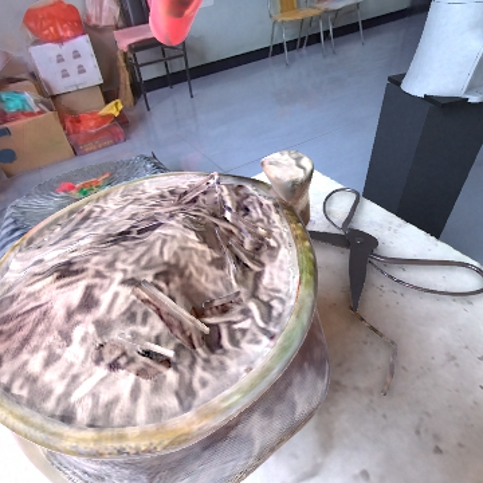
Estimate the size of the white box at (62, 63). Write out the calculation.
True span ~ 35.3 cm
Opposite edges: (36, 70), (95, 56)
Apparent span = sqrt((95 - 36)**2 + (70 - 56)**2) = 61 px
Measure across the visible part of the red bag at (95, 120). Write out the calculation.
True span ~ 29.9 cm
Opposite edges: (65, 124), (113, 118)
Apparent span = sqrt((113 - 65)**2 + (124 - 118)**2) = 48 px
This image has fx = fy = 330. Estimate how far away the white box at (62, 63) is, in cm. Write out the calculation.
Distance from the camera = focal length * true span / apparent span = 330 * 35.3 / 61 = 191.0 cm
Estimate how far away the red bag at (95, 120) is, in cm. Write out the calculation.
Distance from the camera = focal length * true span / apparent span = 330 * 29.9 / 48 = 205.6 cm
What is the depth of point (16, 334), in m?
0.14
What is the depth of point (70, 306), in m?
0.14
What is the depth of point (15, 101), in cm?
173.9
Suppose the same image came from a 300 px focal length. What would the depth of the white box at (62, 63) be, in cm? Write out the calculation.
Distance from the camera = focal length * true span / apparent span = 300 * 35.3 / 61 = 173.6 cm
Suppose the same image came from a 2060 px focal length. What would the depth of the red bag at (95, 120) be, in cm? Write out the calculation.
Distance from the camera = focal length * true span / apparent span = 2060 * 29.9 / 48 = 1283.2 cm
